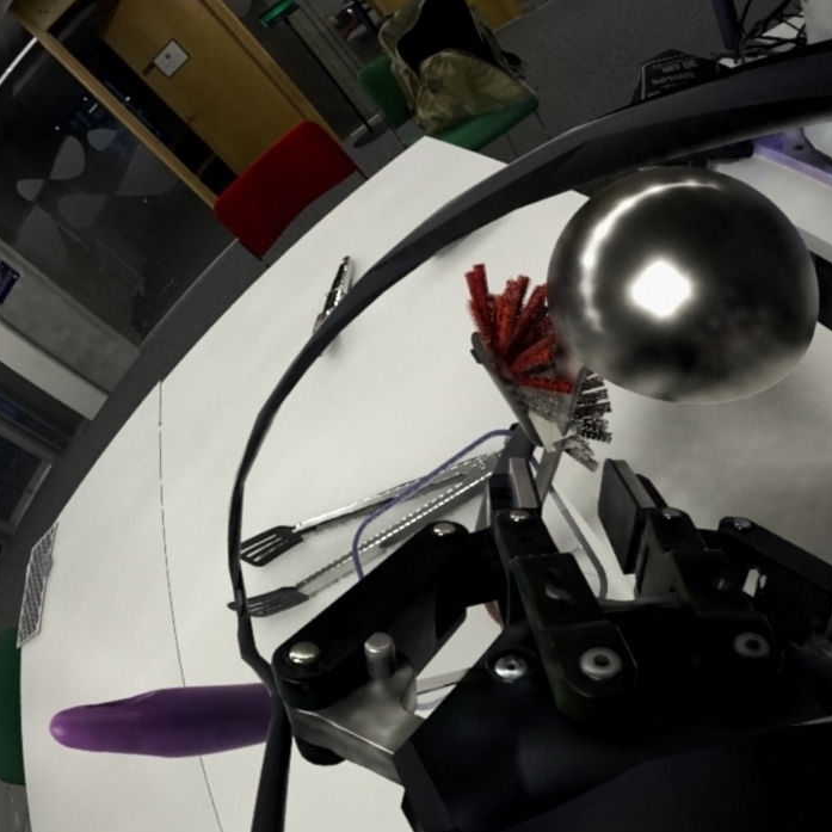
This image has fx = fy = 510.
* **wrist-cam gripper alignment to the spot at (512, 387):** 0.016 metres to the left, then 0.028 metres up
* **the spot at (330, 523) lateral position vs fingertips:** 0.171 metres to the left
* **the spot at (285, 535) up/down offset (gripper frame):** 0.191 metres down
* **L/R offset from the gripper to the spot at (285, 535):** 0.221 metres to the left
